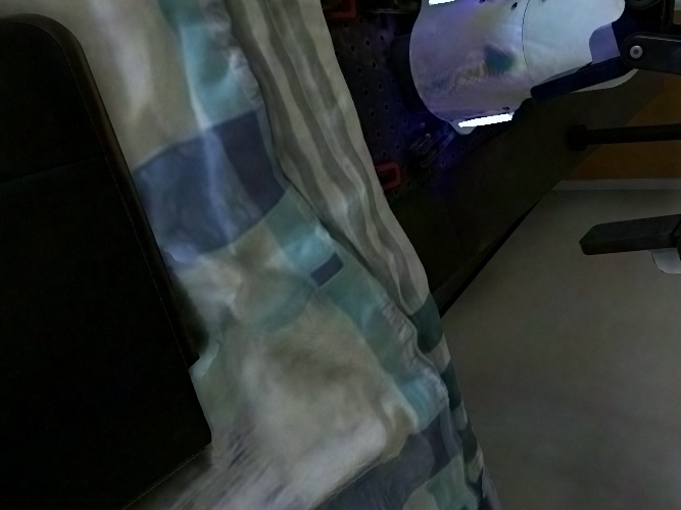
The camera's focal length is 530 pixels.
Measured from the camera, the spot at pixel (124, 462) is 0.278 meters away.
The spot at pixel (596, 421) is at a depth of 1.334 meters.
The spot at pixel (326, 257) lies at roughly 0.335 meters from the camera.
Looking through the camera, the spot at pixel (259, 126) is about 0.293 meters away.
The distance between the camera and the spot at pixel (527, 148) comes out to 0.893 meters.
